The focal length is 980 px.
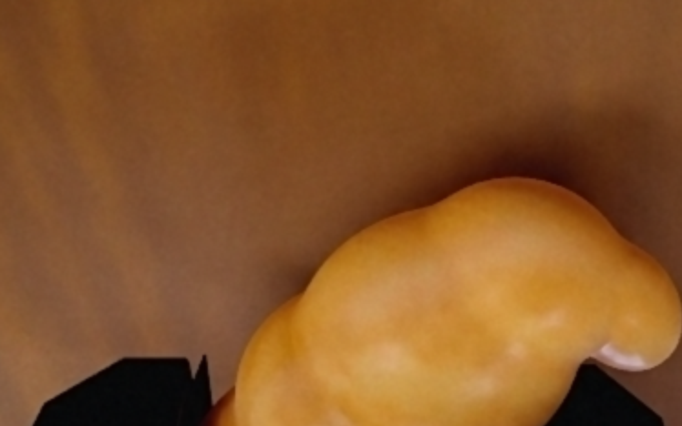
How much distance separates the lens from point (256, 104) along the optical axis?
0.097 m

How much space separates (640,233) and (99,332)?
0.210 feet

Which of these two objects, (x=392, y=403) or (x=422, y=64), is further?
(x=422, y=64)

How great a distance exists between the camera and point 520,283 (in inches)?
2.80

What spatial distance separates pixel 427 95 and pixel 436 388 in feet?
0.111

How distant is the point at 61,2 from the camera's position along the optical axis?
91 millimetres

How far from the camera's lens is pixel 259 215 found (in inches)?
4.18

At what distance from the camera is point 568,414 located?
86 millimetres

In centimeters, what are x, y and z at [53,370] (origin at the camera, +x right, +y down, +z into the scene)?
(-3.6, 2.0, 12.3)

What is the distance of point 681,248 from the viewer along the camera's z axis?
0.107 metres

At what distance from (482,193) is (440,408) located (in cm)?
1.7

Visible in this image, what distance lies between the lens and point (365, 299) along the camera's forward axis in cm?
7.4

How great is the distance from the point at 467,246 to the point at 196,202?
41 mm

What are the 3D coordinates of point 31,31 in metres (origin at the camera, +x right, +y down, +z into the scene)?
(-0.029, -0.017, 0.093)

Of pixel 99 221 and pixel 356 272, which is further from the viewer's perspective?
pixel 99 221

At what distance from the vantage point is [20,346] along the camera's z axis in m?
0.121

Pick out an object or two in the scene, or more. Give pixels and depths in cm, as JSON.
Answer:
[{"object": "croissant", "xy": [460, 352], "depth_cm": 7.2}]

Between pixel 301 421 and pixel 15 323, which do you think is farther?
pixel 15 323
